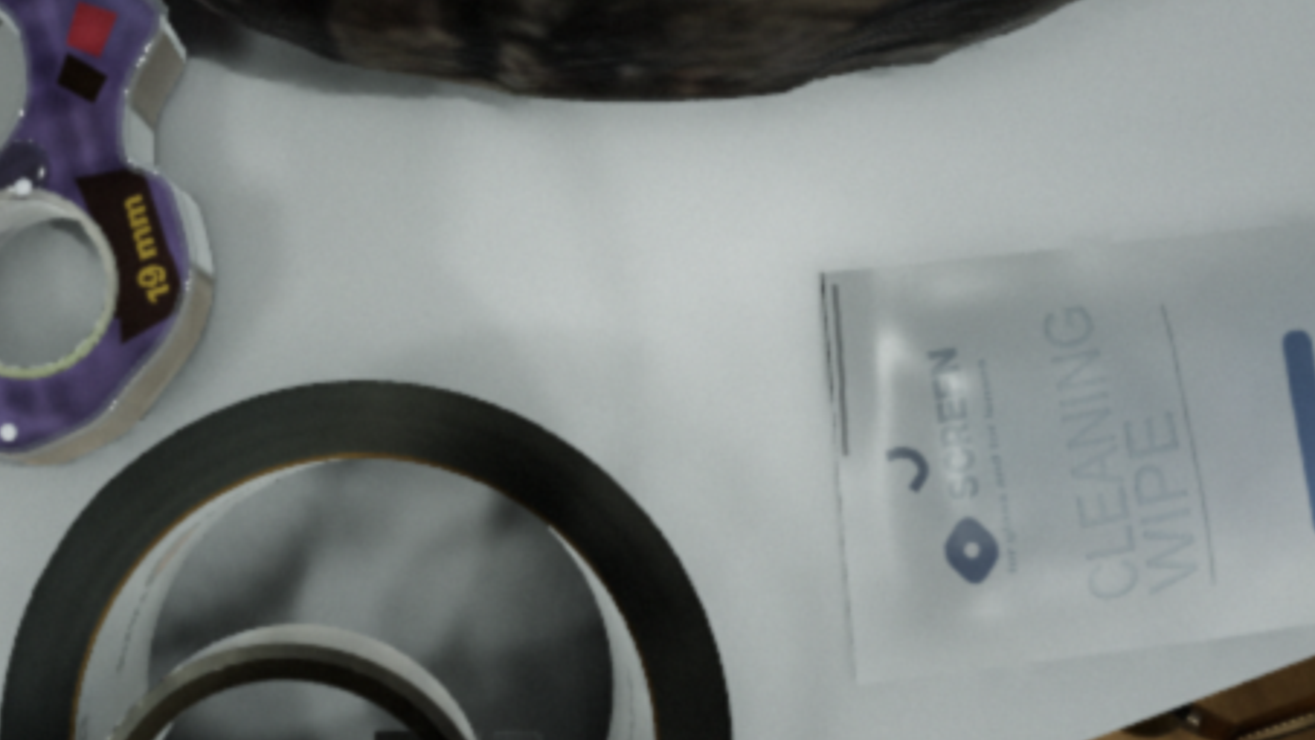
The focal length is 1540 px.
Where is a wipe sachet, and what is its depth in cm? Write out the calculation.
Position in the image: (1197, 497)
Opposite edges: (1073, 247), (1116, 652)
Size in pixels = √((1116 − 1073)² + (652 − 247)²) = 407 px
Real size ≈ 6.7 cm
Depth = focal length × real size / size in pixels = 1540 × 6.7 / 407 = 25.4 cm
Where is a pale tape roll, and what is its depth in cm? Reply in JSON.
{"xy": [233, 663], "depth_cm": 17.4}
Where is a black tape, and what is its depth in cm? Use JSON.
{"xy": [677, 697], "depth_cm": 20.4}
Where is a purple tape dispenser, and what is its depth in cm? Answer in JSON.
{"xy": [21, 140], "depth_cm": 23.3}
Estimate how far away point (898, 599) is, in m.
0.252
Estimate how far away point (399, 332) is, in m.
0.256
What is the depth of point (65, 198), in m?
0.233
